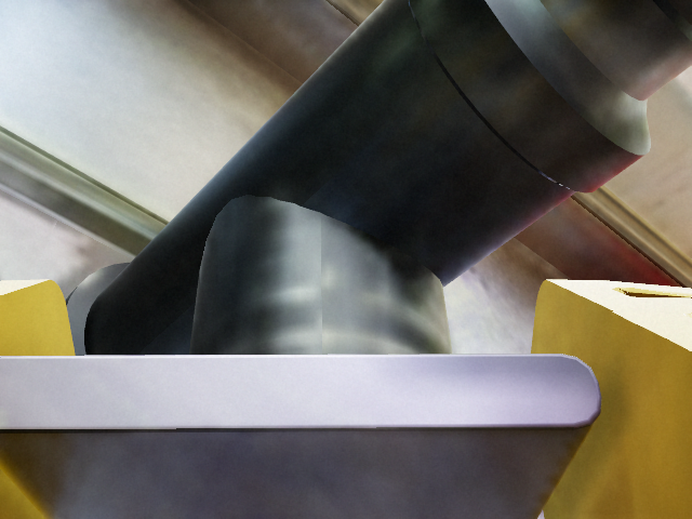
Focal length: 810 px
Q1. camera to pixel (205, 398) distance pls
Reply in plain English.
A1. Around 4.7 cm.

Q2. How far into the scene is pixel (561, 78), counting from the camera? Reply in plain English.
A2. 10.5 cm.

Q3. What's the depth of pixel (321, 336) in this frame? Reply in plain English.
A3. I'd say 10.8 cm.

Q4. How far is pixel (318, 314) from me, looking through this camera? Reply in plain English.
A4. The camera is 11.1 cm from pixel (318, 314).

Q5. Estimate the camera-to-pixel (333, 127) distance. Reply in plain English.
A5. 12.2 cm.

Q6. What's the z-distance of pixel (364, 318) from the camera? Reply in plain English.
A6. Somewhere near 11.2 cm.

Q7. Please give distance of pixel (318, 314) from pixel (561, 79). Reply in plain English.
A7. roughly 4.5 cm

